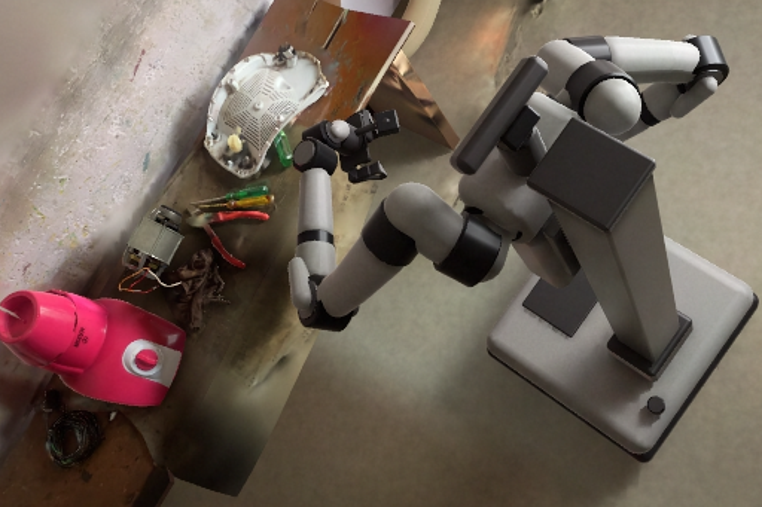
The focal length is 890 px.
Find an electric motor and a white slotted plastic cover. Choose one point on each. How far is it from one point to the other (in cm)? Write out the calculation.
Electric motor: at (145, 238), depth ≈ 201.9 cm
White slotted plastic cover: at (256, 95), depth ≈ 209.4 cm
Gap across the image ≈ 41.6 cm
Depth gap = 209.4 - 201.9 = 7.5 cm
Straight-line distance = sqrt(gap across the image^2 + depth gap^2) = sqrt(41.6^2 + 7.5^2) = 42.3 cm
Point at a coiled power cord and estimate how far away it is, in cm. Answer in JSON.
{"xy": [76, 461], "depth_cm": 200.5}
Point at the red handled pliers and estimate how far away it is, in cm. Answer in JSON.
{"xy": [206, 220], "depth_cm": 208.1}
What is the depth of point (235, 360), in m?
2.00
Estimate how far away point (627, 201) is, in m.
1.10
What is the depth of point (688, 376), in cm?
201.5
